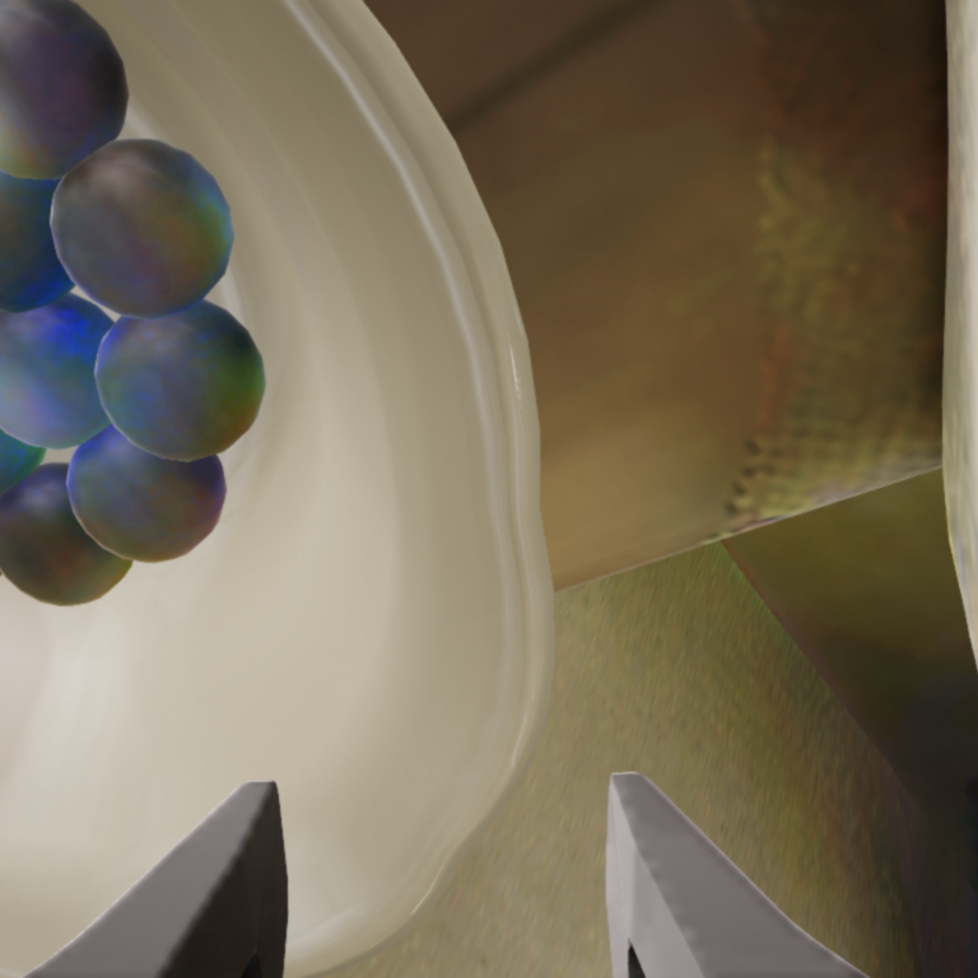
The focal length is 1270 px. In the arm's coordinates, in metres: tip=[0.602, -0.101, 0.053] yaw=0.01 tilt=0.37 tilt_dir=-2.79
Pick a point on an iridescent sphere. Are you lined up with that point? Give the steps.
Iridescent sphere: pixel (26, 70)
Where the gripper would land: (522, 671)
Gap right in the image ≈ -0.073 m
Gap up in the image ≈ 0.048 m
Image right, in the arm's axes = (cos(yaw), sin(yaw)) = (cos(0.01), sin(0.01)) = (1.000, 0.010)
Image up, in the arm's axes = (-sin(yaw), cos(yaw)) = (-0.010, 1.000)
Move = gap right × image right + gap up × image up = -0.073 × (1.000, 0.010) + 0.048 × (-0.010, 1.000) = (-0.073, 0.047) m
Target = tip + move = (0.602, -0.101) + (-0.073, 0.047) = (0.529, -0.054) m
Length of the move = √((-0.073)² + 0.047²) = 0.087 m
Lined up (within 0.02 m)? 0.087 ≥ 0.02, so no
